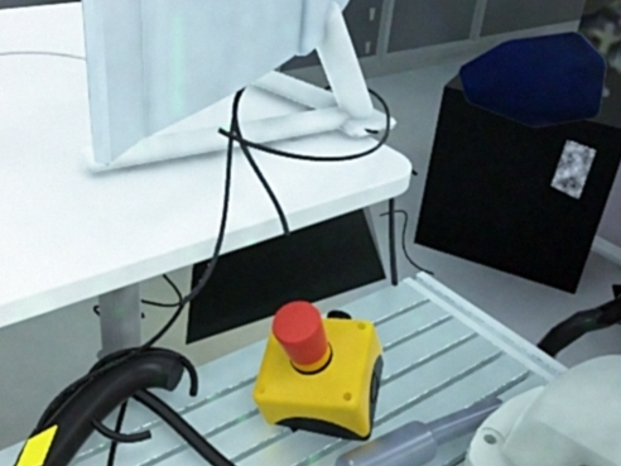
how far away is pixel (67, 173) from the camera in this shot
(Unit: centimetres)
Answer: 63.2 cm
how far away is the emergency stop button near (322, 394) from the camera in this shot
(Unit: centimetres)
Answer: 50.5 cm
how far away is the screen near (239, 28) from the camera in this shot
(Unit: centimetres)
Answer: 52.0 cm
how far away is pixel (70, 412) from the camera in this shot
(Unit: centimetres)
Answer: 48.8 cm
